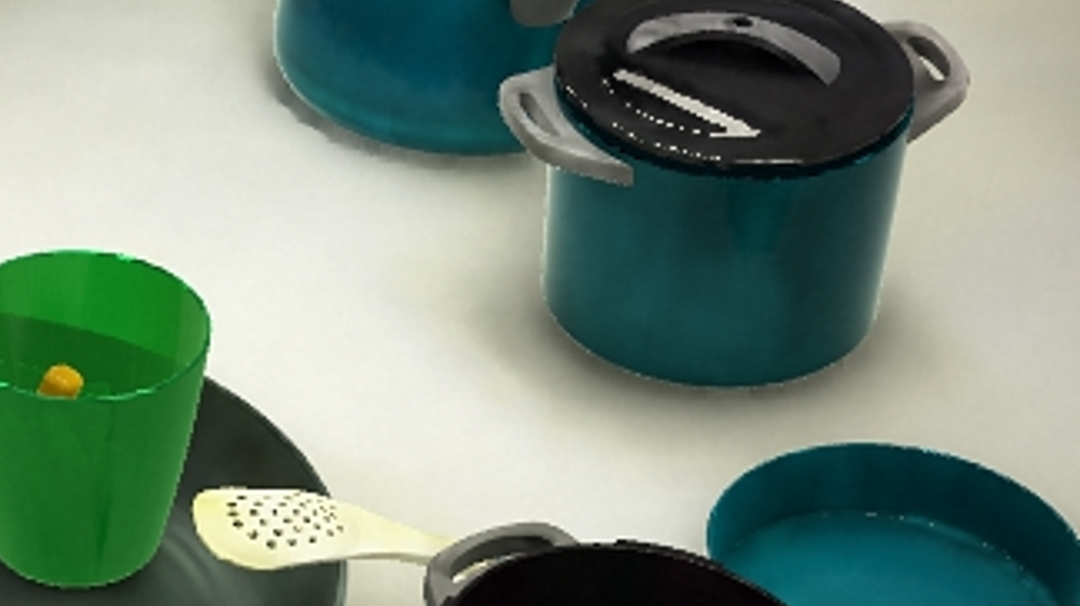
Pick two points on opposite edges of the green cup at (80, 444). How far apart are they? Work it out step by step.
Physical size ≈ 10.1 cm
Opposite edges: (80, 249), (80, 586)
Size in pixels = 586 - 249 = 337 px
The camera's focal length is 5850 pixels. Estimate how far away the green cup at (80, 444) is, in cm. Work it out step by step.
Distance = focal length * physical size / size in pixels = 5850 * 10.1 / 337 = 175.3 cm
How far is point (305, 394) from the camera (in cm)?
184.0
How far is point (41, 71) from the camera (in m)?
1.99
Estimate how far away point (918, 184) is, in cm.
194.8
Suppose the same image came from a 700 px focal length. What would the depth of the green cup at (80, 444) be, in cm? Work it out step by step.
Distance = focal length * physical size / size in pixels = 700 * 10.1 / 337 = 21.0 cm
